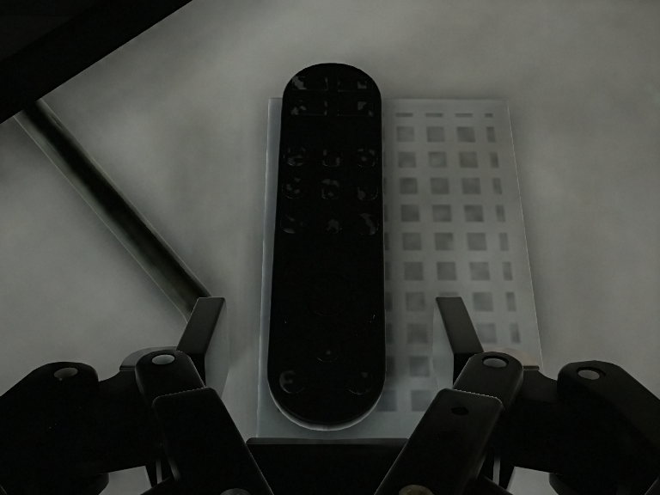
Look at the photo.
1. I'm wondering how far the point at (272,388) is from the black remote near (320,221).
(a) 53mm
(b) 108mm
a
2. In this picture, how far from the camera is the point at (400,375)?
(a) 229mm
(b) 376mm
a
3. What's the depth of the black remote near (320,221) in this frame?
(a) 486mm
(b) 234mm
b
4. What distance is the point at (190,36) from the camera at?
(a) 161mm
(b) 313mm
b
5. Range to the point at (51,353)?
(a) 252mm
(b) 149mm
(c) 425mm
a
